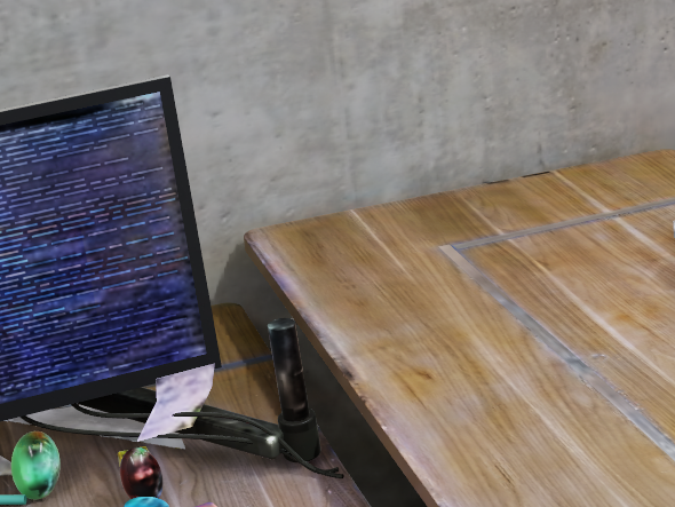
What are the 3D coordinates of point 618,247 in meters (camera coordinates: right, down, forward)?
(0.401, -0.008, 2.367)

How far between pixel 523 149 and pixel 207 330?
2.617 ft

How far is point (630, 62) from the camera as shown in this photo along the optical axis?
8.742 feet

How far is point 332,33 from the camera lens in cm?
250.9

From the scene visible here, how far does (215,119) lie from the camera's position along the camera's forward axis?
8.210ft

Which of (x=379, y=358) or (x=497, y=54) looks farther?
(x=497, y=54)

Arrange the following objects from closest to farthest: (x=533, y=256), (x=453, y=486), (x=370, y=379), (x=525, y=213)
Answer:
(x=453, y=486)
(x=370, y=379)
(x=533, y=256)
(x=525, y=213)

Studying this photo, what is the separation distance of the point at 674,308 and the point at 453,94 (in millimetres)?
597

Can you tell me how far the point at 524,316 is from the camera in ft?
7.164

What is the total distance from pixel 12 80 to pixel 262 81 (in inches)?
14.68

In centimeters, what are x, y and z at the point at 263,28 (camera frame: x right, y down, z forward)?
(-11.0, -33.7, 247.6)

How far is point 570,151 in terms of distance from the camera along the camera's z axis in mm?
2687

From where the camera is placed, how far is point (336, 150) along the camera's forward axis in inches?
101.32

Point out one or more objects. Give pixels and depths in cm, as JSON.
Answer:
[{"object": "dark red ellipsoid", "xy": [143, 477], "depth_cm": 202.8}]

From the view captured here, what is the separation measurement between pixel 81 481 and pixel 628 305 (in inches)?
29.40

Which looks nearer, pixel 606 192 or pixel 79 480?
pixel 79 480

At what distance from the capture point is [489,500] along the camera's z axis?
69.66 inches

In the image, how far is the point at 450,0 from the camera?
2544mm
